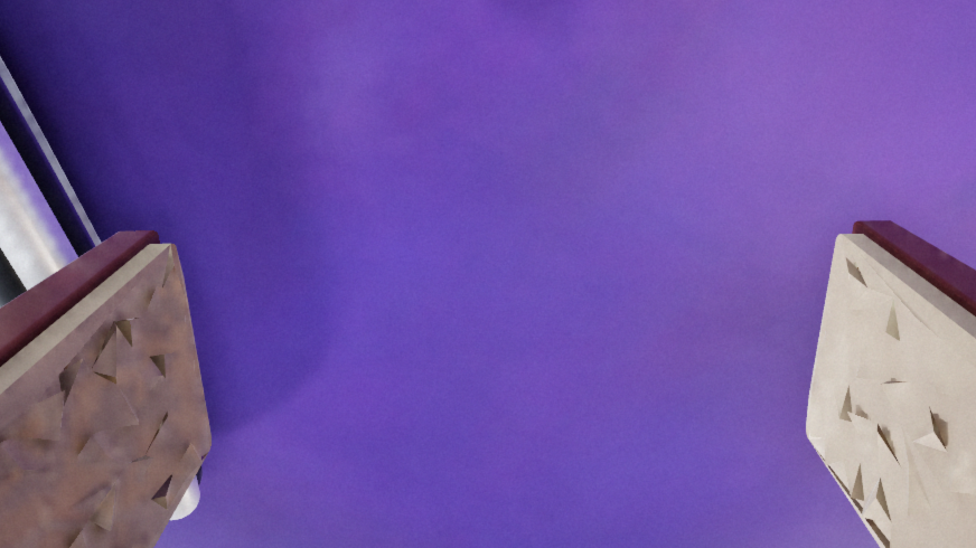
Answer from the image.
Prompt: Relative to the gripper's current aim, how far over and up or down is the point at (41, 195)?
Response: 5.3 centimeters to the left / 1.0 centimeters up

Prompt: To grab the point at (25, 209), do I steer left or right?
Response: left

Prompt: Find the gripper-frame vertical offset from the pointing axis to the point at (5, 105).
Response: 2.0 centimeters up

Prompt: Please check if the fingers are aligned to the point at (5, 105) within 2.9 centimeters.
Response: no

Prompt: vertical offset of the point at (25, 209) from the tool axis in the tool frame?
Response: 0.9 centimeters up

